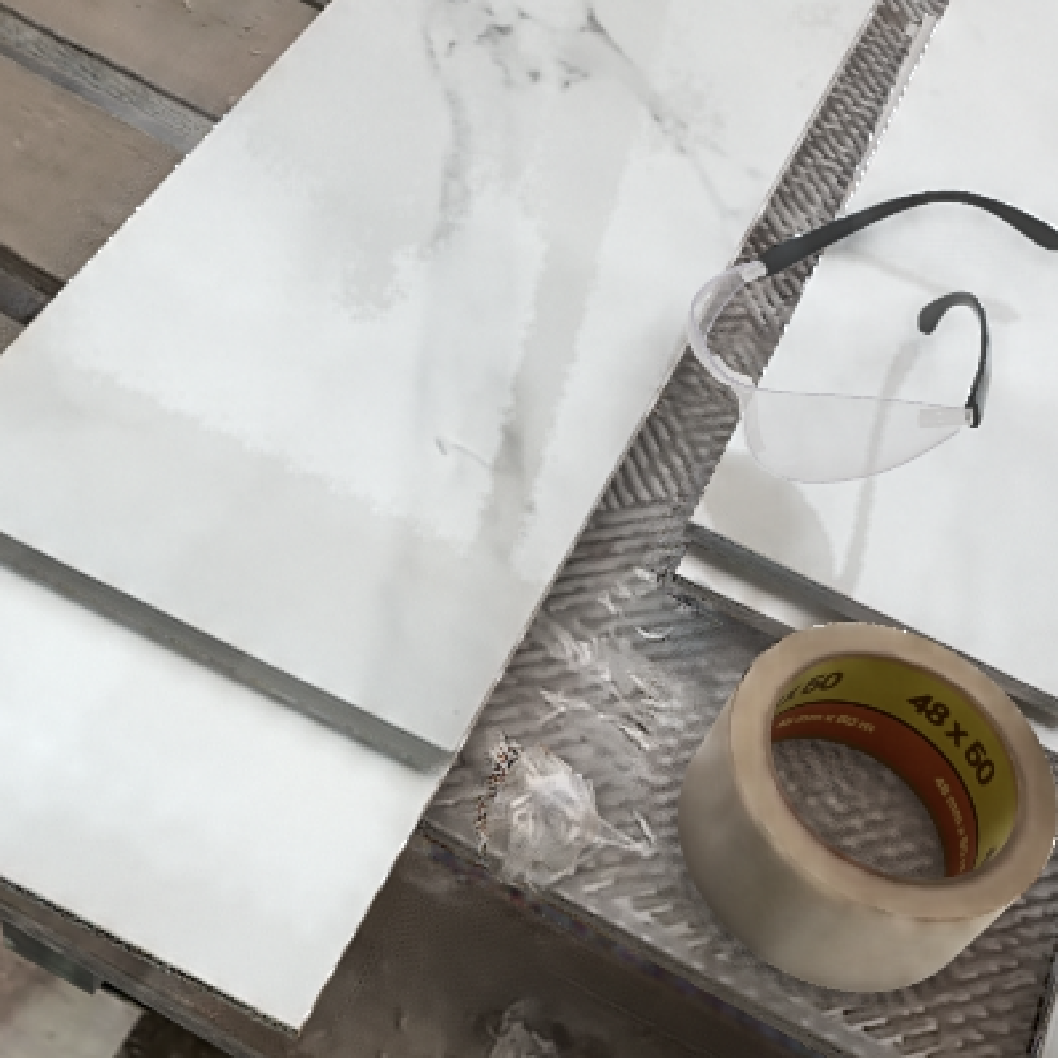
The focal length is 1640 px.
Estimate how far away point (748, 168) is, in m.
0.673
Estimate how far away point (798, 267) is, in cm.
67.5
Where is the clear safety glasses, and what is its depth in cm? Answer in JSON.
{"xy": [777, 421], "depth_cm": 54.6}
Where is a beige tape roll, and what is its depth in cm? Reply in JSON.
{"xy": [806, 921], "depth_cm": 47.5}
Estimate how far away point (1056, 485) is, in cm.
58.9
